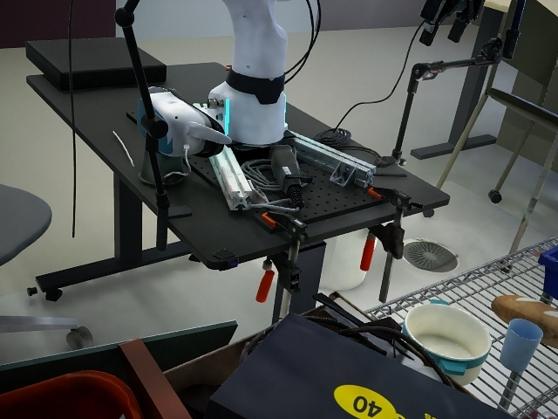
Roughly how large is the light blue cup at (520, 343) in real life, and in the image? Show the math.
True span ≈ 7.8 cm
Edge pixels: (512, 370), (528, 321)
Apparent span = √((528 − 512)² + (370 − 321)²) = 52 px
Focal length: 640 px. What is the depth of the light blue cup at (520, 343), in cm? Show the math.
Distance from the camera = focal length × true span / apparent span = 640 × 7.8 / 52 = 96.0 cm
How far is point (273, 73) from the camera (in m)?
1.300
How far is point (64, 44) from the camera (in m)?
1.837
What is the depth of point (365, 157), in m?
1.514
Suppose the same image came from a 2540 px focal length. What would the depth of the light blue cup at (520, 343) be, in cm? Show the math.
Distance from the camera = focal length × true span / apparent span = 2540 × 7.8 / 52 = 381.0 cm
